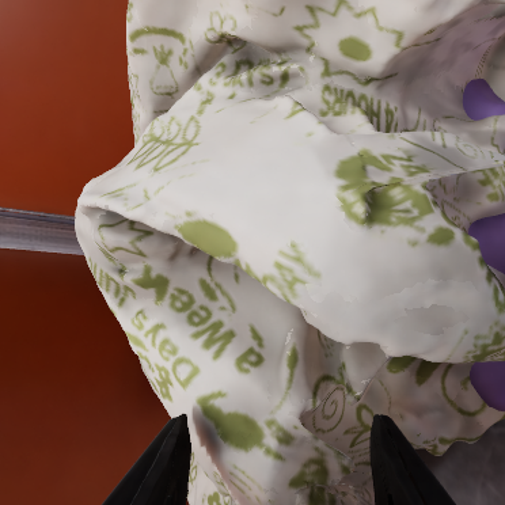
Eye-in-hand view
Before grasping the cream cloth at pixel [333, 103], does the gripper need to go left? nope
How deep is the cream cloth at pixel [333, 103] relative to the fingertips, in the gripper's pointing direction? approximately 3.9 centimetres
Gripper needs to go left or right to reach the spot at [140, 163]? left
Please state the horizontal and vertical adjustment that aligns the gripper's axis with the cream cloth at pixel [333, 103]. 1.5 centimetres right, 7.8 centimetres up
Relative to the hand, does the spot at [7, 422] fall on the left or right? left
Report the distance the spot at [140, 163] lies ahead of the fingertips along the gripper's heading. approximately 2.5 centimetres
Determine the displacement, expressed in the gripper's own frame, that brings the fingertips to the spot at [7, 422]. 23.9 centimetres left, 20.1 centimetres down, 15.8 centimetres forward
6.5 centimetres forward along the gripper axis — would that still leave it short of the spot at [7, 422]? yep
